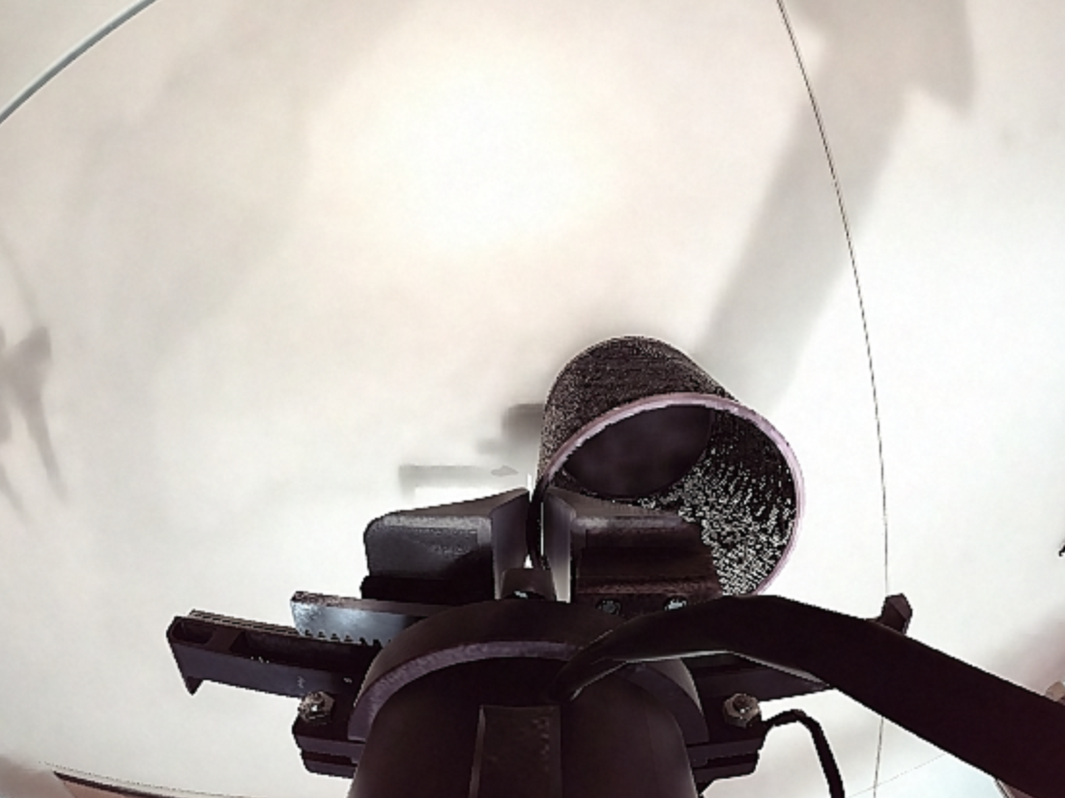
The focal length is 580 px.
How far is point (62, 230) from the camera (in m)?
0.247
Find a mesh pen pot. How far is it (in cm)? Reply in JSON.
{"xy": [646, 424], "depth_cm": 26.6}
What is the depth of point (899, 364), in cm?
26.2
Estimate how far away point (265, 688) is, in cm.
10.3
